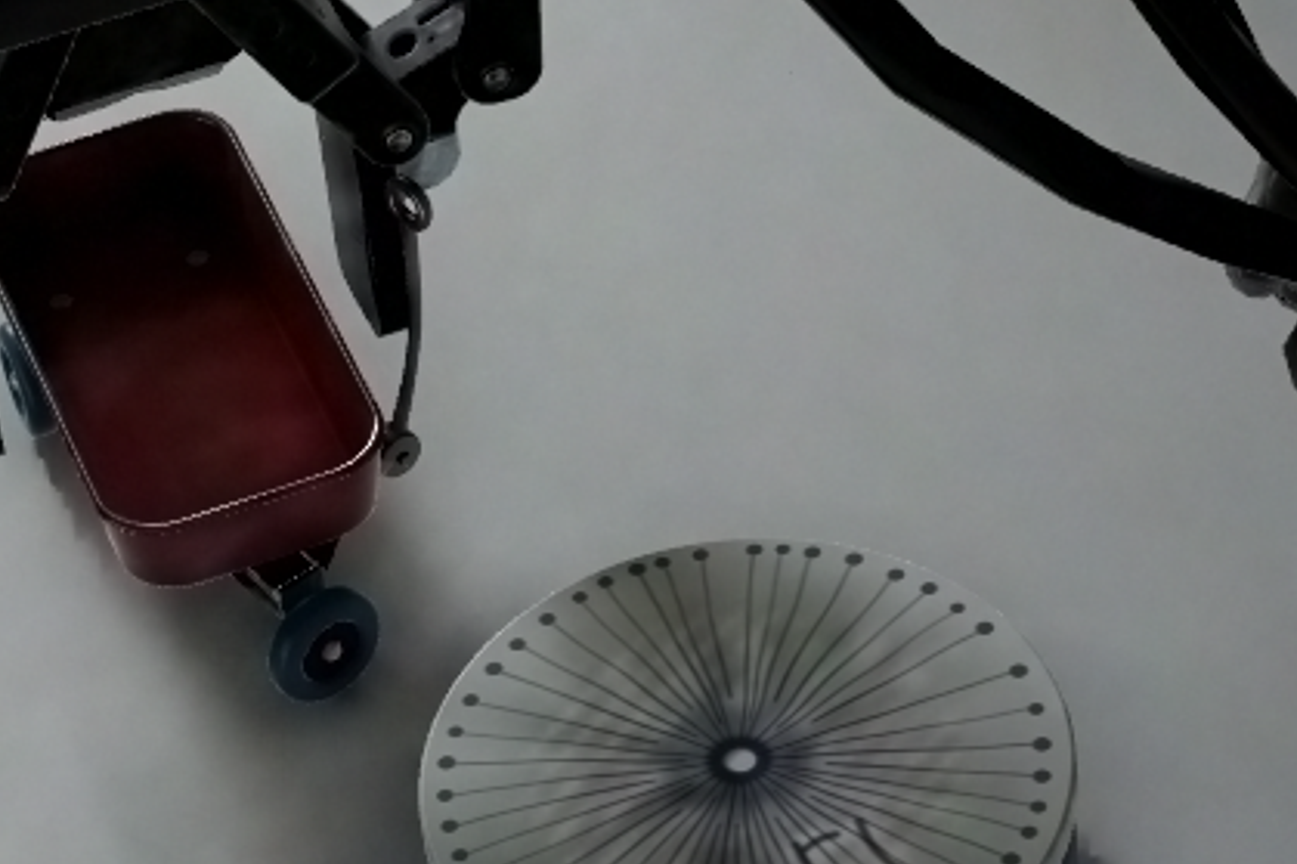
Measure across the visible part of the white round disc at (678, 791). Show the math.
True span ≈ 10.2 cm
Opposite edges: (417, 791), (1077, 791)
Span in pixels = 1077 - 417 = 660 px
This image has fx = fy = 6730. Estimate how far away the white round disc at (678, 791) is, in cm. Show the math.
Distance = focal length × true span / span in pixels = 6730 × 10.2 / 660 = 104.0 cm
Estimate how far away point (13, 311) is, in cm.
114.4
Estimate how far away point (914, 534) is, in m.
1.127
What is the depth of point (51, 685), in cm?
113.7
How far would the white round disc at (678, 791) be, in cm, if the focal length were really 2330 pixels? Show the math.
Distance = focal length × true span / span in pixels = 2330 × 10.2 / 660 = 36.0 cm
